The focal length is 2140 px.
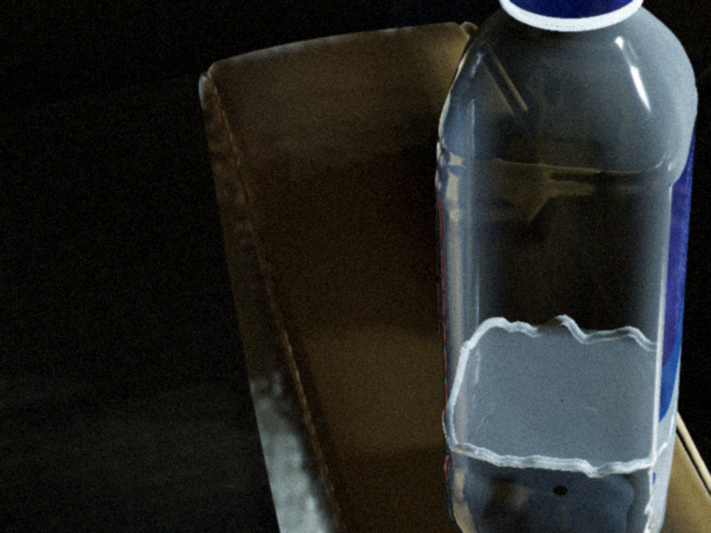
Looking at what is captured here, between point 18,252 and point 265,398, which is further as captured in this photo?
point 18,252

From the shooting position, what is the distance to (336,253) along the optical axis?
2.263ft

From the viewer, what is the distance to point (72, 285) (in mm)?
1849

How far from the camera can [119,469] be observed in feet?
5.423

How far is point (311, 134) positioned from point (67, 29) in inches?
59.38

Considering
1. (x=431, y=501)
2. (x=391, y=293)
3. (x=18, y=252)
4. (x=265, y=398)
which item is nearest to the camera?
(x=431, y=501)

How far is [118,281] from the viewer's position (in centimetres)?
184.9

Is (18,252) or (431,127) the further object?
(18,252)

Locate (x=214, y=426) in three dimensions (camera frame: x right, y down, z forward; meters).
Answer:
(-0.111, 0.126, 1.689)

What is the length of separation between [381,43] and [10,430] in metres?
0.976

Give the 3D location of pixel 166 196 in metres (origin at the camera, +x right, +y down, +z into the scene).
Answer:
(-0.172, -0.064, 1.951)

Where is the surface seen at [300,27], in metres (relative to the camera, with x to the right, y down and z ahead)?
(-0.056, -0.244, 2.189)

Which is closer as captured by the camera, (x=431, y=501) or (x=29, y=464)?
(x=431, y=501)

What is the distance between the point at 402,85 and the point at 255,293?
0.103 meters

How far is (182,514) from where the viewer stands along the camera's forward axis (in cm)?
160.9

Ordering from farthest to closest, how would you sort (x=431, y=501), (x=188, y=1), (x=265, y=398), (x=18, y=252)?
(x=188, y=1), (x=18, y=252), (x=265, y=398), (x=431, y=501)

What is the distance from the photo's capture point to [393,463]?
0.610m

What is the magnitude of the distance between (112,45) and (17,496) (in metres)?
0.675

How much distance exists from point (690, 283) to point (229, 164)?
16.9 cm

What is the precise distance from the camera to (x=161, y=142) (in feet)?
6.639

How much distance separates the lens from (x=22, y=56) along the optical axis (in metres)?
2.170

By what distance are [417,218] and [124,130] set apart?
1371 mm

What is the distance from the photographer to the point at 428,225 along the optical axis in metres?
0.697
